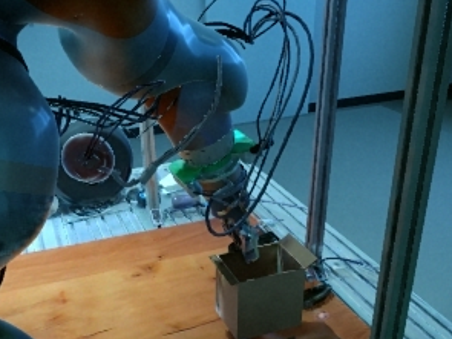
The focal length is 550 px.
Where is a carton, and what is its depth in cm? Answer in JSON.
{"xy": [245, 312], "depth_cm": 95.5}
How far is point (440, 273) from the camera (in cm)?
253.7
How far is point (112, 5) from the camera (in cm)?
46.2
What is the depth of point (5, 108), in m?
0.43
